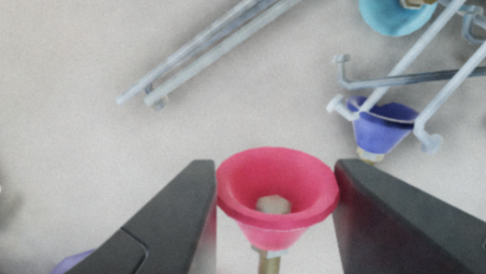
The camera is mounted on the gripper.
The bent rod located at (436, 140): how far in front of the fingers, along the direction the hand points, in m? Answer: 0.037 m
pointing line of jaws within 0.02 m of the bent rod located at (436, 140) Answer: no
